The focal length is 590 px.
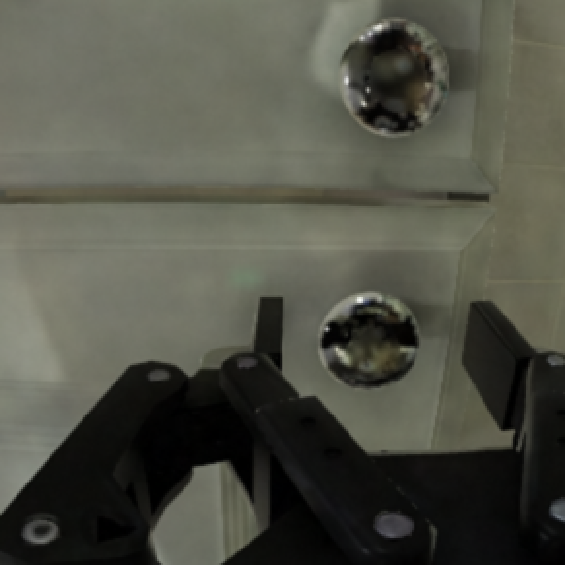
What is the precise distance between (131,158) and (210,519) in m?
0.135

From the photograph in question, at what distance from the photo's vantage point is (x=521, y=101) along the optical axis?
1.514ft

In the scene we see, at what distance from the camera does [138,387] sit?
0.368ft

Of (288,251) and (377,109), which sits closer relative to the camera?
(377,109)

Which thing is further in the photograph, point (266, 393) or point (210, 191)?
point (210, 191)

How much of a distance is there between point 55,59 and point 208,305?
8.6cm

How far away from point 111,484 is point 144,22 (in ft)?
0.397

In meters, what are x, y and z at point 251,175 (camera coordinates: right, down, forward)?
(-0.009, -0.031, 0.169)

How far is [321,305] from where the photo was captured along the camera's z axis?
181 millimetres

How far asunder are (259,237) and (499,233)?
388 mm

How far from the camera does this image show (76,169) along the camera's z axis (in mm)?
163

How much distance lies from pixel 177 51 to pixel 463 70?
0.082 meters

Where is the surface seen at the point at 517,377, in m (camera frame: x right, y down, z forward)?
(0.056, 0.023, 0.132)

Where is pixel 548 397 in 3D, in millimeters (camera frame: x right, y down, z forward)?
(50, 22, 101)

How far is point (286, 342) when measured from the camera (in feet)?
0.605

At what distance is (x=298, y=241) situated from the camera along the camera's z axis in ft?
0.572

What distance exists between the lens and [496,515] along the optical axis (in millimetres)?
81

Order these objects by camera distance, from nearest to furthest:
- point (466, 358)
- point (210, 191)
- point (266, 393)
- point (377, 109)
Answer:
1. point (266, 393)
2. point (377, 109)
3. point (466, 358)
4. point (210, 191)

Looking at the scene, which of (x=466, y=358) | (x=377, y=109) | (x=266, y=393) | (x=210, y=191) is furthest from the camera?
(x=210, y=191)

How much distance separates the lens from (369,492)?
0.079 meters

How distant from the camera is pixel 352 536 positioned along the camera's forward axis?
0.235 feet

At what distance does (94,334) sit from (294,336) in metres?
0.063
